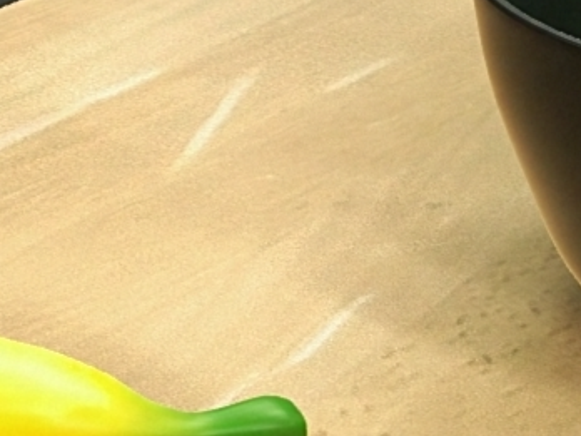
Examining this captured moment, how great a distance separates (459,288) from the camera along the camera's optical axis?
43.6 centimetres

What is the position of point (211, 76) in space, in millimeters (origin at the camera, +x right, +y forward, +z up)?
(-20, 562, 35)

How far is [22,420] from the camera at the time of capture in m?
0.330

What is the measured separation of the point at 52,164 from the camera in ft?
1.653

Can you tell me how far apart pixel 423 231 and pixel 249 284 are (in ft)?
0.144

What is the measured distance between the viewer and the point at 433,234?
1.515ft

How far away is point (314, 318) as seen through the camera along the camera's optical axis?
1.391ft

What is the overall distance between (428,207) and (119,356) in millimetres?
94

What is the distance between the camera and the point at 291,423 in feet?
1.132

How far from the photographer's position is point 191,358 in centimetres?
40.8

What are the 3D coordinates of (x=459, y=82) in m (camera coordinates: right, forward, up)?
(0.041, 0.553, 0.033)

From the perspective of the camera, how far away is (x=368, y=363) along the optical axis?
406 millimetres

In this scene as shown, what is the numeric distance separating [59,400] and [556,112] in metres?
0.097

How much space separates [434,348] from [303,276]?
0.134 feet

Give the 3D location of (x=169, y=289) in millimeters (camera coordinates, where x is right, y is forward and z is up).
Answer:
(-23, 437, -14)

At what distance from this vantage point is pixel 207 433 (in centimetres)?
34.1
